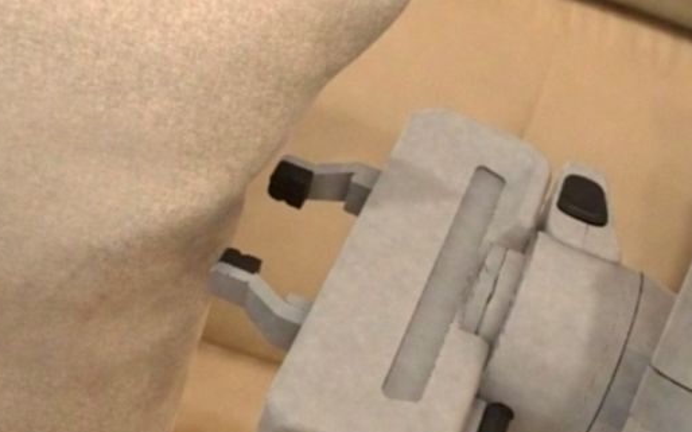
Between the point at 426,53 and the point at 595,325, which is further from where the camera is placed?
the point at 426,53

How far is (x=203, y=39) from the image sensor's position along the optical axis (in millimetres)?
426

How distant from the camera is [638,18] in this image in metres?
0.90

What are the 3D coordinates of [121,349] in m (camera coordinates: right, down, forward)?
(-0.101, 0.060, 0.523)

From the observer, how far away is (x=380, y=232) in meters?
0.50

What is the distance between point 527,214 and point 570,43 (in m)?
0.39

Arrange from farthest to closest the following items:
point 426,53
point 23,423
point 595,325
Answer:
point 426,53 > point 23,423 > point 595,325

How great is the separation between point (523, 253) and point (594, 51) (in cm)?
40.1

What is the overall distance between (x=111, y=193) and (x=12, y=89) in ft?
0.18

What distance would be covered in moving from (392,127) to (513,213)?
34.6cm

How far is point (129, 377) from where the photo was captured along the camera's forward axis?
54.4 centimetres

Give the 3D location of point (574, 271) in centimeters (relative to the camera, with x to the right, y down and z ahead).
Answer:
(9.3, 2.2, 47.5)

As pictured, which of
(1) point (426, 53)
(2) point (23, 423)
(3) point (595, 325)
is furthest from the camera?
(1) point (426, 53)

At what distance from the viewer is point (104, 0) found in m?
0.42

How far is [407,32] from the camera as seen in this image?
0.85m

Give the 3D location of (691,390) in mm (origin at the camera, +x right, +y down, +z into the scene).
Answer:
(115, 58, 389)

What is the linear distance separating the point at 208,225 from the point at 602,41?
19.12 inches

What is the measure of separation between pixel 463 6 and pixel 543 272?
42.4 centimetres

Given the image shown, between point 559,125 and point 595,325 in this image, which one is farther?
point 559,125

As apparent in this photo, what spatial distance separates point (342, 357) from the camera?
45.6 cm

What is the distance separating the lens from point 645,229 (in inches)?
35.12

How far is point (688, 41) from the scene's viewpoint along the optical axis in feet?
2.96

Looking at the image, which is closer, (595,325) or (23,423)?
(595,325)
